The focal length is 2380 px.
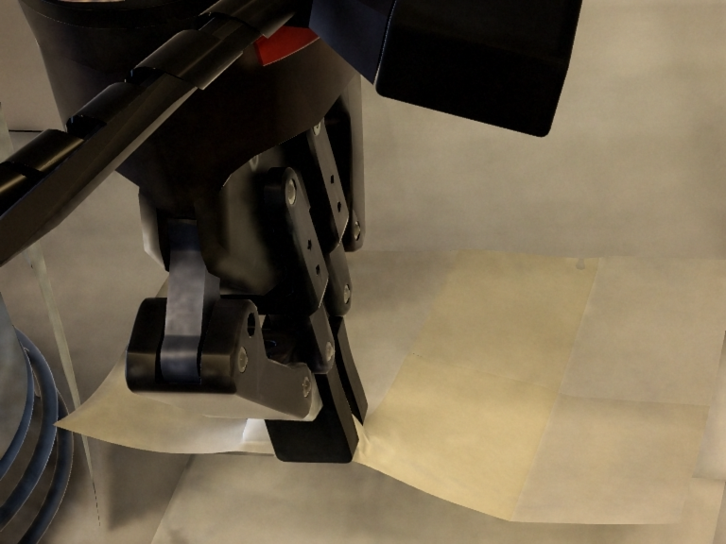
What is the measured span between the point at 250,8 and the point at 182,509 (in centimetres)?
32.3

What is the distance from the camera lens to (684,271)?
0.742 meters

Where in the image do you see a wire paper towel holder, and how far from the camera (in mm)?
[39, 365], 811 mm

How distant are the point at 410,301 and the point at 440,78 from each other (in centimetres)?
27.1

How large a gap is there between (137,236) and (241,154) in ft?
1.203

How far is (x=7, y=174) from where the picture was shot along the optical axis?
0.468m

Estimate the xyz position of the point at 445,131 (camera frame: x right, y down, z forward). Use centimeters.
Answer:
(3.2, -5.4, 91.2)

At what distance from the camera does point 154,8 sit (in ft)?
1.655

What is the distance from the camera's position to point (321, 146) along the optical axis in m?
0.589

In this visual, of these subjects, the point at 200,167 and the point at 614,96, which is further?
the point at 614,96

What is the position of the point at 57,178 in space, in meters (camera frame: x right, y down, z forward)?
(-0.060, -0.018, 0.464)

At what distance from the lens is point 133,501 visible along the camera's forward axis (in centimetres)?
78.2

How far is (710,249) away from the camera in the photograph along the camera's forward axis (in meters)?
0.828

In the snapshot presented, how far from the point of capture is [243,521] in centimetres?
76.2

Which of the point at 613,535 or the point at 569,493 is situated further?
the point at 613,535

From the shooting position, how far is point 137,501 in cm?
78.2

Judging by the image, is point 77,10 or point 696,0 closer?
point 77,10

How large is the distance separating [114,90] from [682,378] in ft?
0.913
